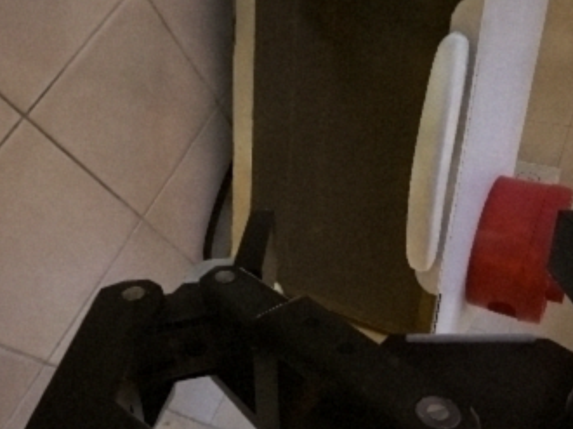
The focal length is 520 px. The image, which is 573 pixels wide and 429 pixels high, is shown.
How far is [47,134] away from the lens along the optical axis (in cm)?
30.6

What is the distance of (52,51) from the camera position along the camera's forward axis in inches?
11.65

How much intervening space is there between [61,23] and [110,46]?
0.033 m

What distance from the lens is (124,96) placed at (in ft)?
1.122

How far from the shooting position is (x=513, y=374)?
3.40 inches

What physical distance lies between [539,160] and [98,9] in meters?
0.614

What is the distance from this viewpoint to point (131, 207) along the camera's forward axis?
0.370 meters

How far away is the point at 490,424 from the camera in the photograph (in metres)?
0.076

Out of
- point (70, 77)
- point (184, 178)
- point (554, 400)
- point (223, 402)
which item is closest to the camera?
point (554, 400)

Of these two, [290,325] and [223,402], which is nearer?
[290,325]

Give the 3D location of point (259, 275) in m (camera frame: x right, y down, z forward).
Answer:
(-0.006, 0.014, 0.122)

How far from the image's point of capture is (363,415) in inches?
2.96

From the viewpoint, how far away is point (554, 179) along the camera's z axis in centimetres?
67.6

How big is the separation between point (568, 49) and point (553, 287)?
1.822ft

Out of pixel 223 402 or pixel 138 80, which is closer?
pixel 138 80

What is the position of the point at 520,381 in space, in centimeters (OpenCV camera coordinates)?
(3.9, 2.8, 8.5)

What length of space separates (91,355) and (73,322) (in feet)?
0.936

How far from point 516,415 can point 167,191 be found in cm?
34.5

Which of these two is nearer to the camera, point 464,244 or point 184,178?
point 464,244

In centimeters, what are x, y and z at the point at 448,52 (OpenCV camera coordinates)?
(9.0, -8.9, 27.8)

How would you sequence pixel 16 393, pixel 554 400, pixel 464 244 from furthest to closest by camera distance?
pixel 464 244, pixel 16 393, pixel 554 400

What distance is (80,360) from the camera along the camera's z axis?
9.1 cm
